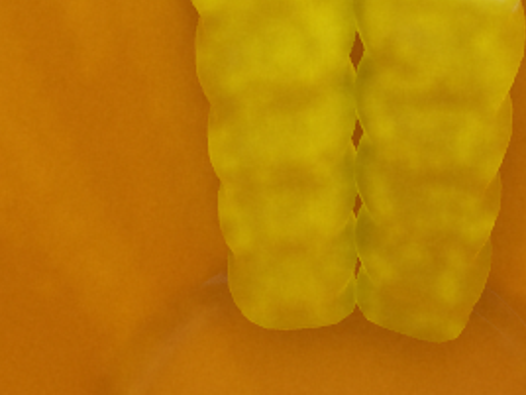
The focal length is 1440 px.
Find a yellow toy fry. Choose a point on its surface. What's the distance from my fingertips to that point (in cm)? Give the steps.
Where the fingertips would meet: at (341, 329), depth ~ 12.4 cm
Yellow toy fry: at (440, 91), depth ~ 10.3 cm
Forward = object depth - fingertip depth = 10.3 - 12.4 = -2.1 cm
Right of the fingertips ~ 0.7 cm
Down from the fingertips ~ -1.8 cm
Straight-line distance = sqrt(forward**2 + right**2 + down**2) = sqrt((-2.1)**2 + 0.7**2 + (-1.8)**2) = 2.9 cm
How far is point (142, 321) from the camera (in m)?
0.138
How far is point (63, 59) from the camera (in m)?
0.107
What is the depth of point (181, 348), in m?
0.140
